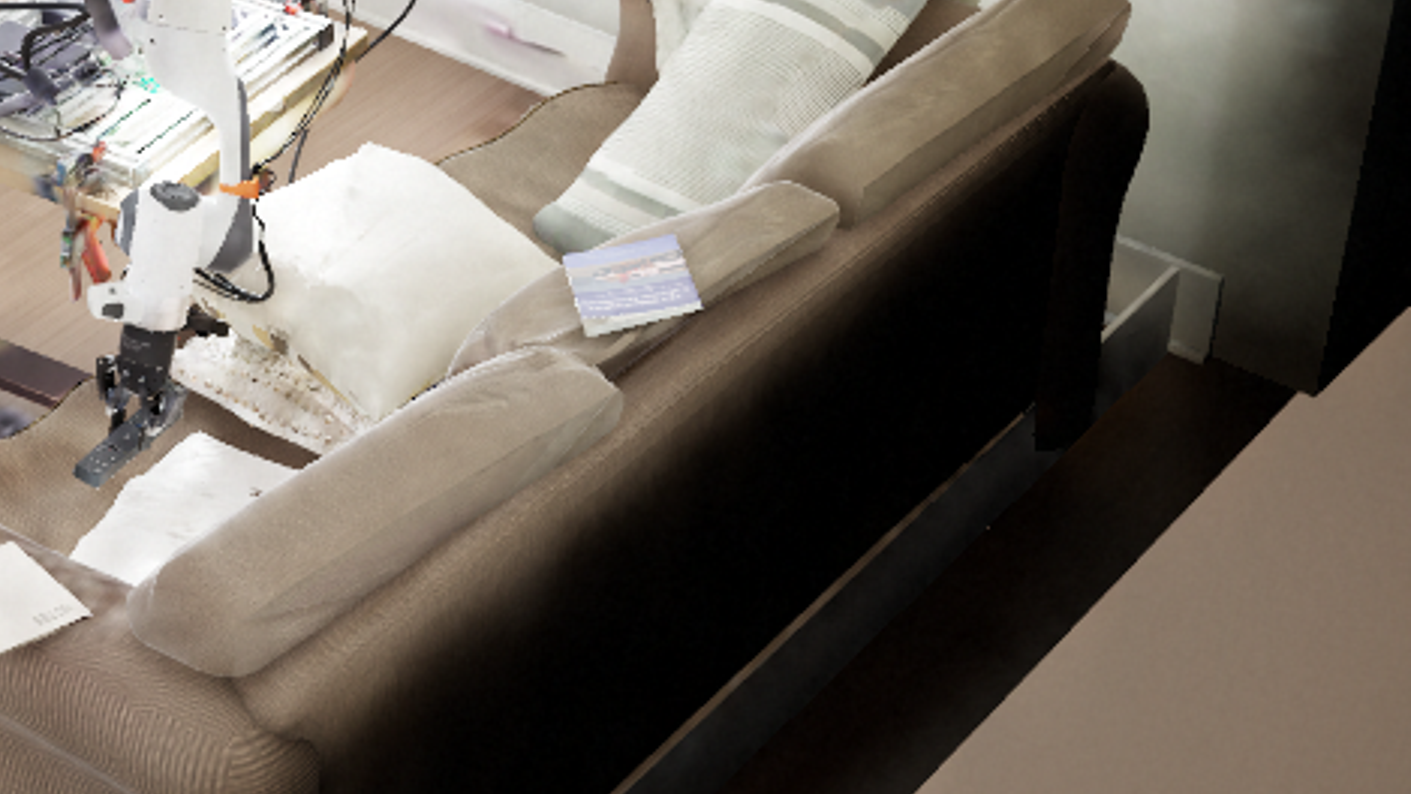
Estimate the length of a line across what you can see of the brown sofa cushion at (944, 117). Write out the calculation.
Actual span ≈ 16.0 cm
Edge pixels: (906, 60), (967, 150)
Span in pixels = √((967 - 906)² + (150 - 60)²) = 109 px
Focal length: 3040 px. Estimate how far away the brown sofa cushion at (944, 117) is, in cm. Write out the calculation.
Distance from the camera = focal length × actual span / span in pixels = 3040 × 16.0 / 109 = 446.2 cm
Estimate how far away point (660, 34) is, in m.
4.94
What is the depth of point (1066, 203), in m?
4.62
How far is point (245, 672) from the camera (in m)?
3.49
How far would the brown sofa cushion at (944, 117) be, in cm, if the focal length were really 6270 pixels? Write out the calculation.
Distance from the camera = focal length × actual span / span in pixels = 6270 × 16.0 / 109 = 920.4 cm
